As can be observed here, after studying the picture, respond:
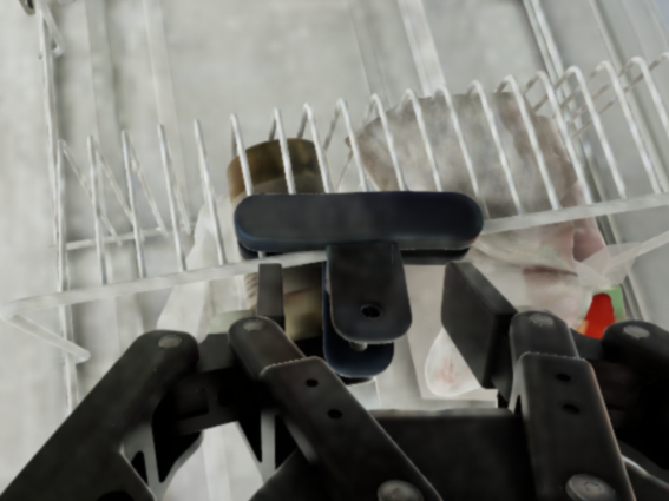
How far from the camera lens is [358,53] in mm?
363

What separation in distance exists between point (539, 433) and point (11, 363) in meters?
0.280

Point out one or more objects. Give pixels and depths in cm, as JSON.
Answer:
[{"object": "dark bag clip", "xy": [356, 228], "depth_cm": 18.2}]

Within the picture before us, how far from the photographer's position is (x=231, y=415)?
11.6cm

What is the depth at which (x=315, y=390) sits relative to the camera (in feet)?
0.295

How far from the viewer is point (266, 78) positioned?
349 millimetres

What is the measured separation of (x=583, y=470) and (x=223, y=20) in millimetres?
354

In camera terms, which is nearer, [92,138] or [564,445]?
[564,445]

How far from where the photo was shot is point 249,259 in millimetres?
187

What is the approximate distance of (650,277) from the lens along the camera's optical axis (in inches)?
13.01

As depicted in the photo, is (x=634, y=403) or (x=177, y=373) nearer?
(x=177, y=373)

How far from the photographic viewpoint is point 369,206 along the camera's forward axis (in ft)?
0.611

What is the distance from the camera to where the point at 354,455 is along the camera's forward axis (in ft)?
0.249

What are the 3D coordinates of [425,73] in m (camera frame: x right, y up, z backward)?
(0.057, 0.115, -0.366)

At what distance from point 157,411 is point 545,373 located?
7.8cm

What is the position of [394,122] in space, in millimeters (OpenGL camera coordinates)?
(24, 53, -230)

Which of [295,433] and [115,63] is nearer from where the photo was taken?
[295,433]
